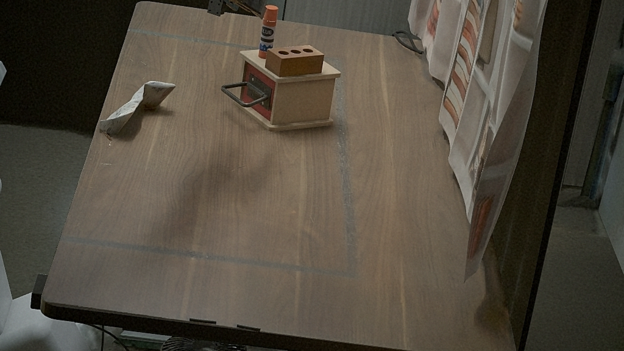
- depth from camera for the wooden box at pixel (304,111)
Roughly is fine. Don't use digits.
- Eleven feet.
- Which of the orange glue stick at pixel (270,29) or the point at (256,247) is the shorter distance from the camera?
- The point at (256,247).
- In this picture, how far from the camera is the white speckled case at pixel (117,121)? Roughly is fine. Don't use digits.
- Eleven feet.
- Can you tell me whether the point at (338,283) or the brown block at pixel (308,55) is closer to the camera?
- The point at (338,283).
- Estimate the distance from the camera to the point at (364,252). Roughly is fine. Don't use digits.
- Ten feet.
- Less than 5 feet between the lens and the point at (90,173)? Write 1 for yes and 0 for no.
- 0
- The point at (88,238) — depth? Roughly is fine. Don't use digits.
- Nine feet.
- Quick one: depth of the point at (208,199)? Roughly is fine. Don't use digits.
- Ten feet.
